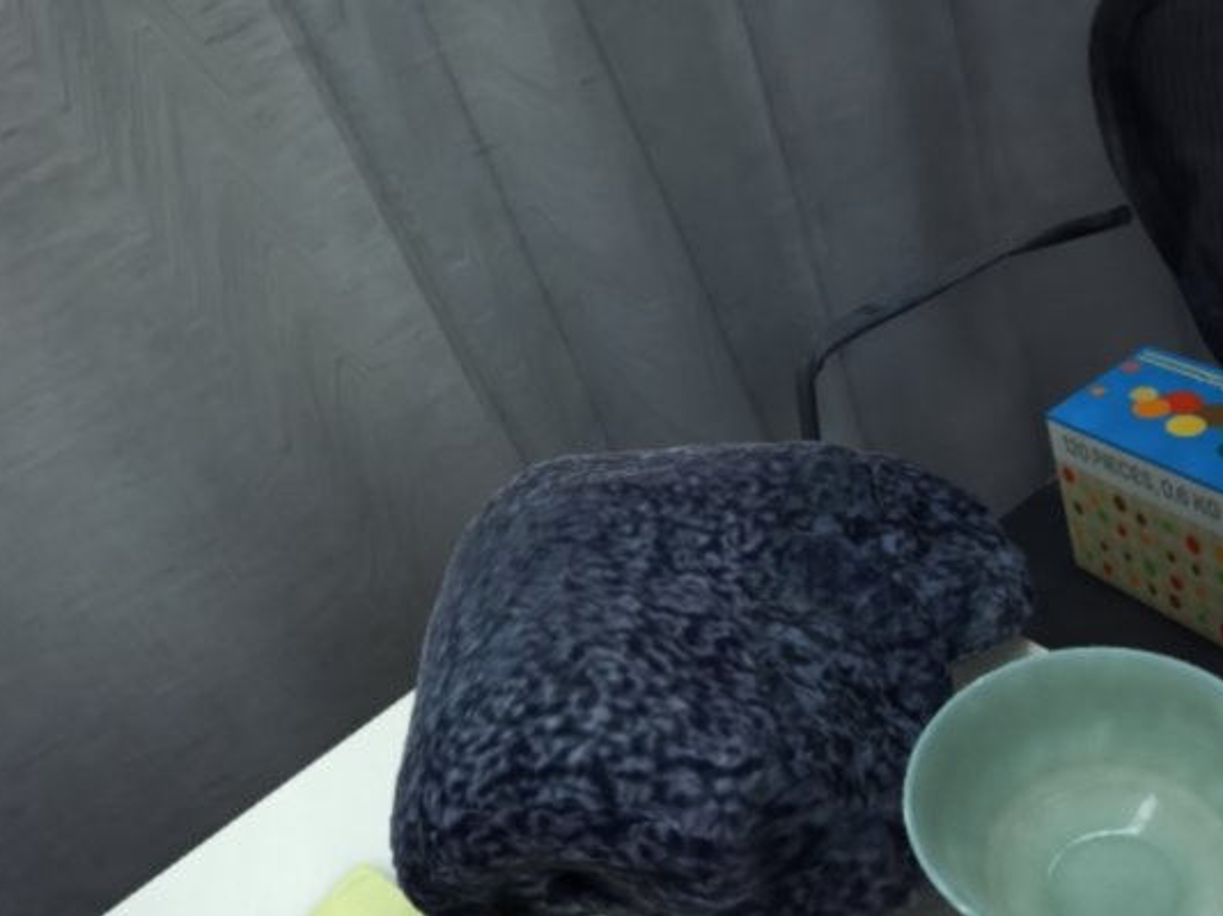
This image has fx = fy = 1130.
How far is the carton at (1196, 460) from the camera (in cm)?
115.2
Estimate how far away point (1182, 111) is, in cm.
123.6
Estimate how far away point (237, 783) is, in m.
1.093
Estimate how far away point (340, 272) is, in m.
1.000
